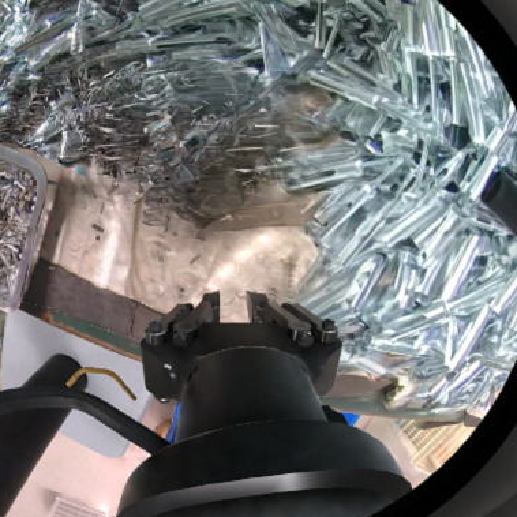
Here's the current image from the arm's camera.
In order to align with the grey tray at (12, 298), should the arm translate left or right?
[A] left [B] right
A
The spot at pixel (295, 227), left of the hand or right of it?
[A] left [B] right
B
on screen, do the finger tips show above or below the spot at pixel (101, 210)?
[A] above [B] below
B
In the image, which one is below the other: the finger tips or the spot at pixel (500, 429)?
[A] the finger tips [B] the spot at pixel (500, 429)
B
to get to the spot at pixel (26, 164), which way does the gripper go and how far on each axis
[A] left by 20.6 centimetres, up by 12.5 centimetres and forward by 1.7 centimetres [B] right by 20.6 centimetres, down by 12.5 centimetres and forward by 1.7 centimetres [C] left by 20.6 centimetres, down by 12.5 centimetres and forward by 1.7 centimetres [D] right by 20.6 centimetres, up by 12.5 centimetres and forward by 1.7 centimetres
A
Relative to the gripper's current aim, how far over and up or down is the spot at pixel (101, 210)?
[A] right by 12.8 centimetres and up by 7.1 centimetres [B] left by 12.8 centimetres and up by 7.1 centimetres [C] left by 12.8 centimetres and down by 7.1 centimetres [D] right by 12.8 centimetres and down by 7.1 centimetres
B
